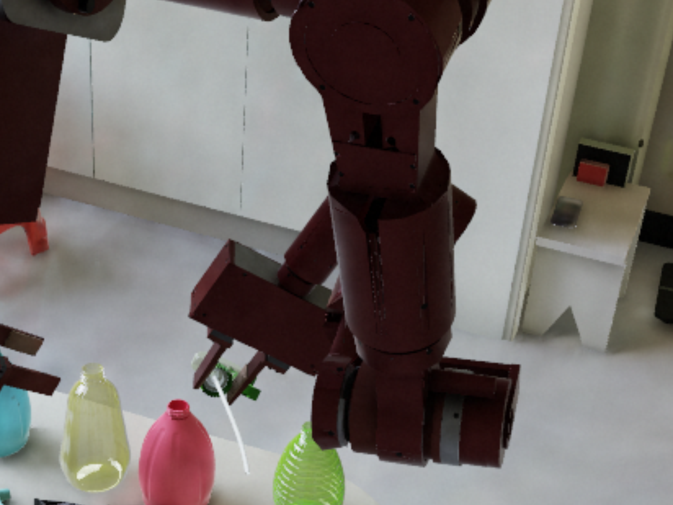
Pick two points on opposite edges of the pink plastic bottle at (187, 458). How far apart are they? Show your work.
Real size ≈ 8.8 cm
Opposite edges: (138, 458), (215, 458)
Size in the image = 215 - 138 = 77 px
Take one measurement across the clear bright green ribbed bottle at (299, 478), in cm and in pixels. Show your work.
Real size ≈ 8.3 cm
Opposite edges: (272, 478), (344, 478)
Size in the image = 344 - 272 = 72 px
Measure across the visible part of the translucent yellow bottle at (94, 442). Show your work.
Real size ≈ 16.0 cm
Opposite edges: (94, 363), (94, 493)
Size in the image = 493 - 363 = 130 px
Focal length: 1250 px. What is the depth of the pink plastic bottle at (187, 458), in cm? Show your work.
Depth = focal length × real size / size in the image = 1250 × 8.8 / 77 = 142.9 cm
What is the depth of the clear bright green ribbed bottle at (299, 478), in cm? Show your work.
Depth = focal length × real size / size in the image = 1250 × 8.3 / 72 = 144.1 cm
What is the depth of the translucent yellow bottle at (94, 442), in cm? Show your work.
Depth = focal length × real size / size in the image = 1250 × 16.0 / 130 = 153.8 cm
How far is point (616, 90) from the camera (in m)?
2.66
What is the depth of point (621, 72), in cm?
263.6
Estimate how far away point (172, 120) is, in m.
2.72
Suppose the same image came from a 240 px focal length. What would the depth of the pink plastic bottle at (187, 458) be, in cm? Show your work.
Depth = focal length × real size / size in the image = 240 × 8.8 / 77 = 27.4 cm
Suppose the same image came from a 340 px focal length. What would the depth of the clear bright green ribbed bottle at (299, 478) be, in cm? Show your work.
Depth = focal length × real size / size in the image = 340 × 8.3 / 72 = 39.2 cm
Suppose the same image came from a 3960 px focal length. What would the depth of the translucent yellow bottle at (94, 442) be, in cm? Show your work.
Depth = focal length × real size / size in the image = 3960 × 16.0 / 130 = 487.4 cm
